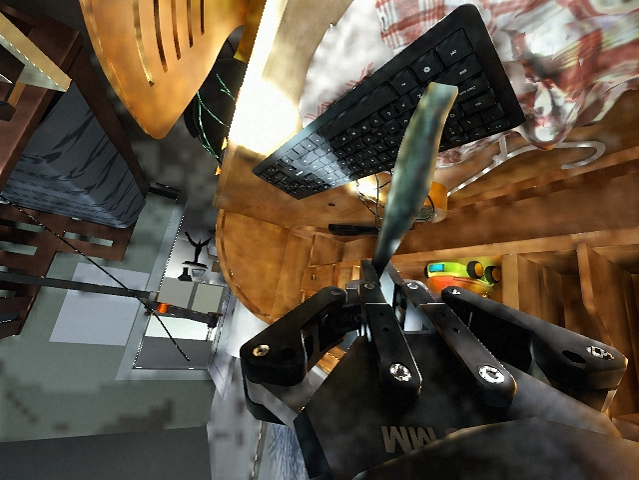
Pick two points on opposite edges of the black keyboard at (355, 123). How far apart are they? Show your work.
Physical size ≈ 41.3 cm
Opposite edges: (251, 169), (501, 60)
Apparent size = √((501 - 251)² + (169 - 60)²) = 273 px
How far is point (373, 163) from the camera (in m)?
0.36
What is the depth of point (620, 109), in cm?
26.1
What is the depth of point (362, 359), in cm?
8.0
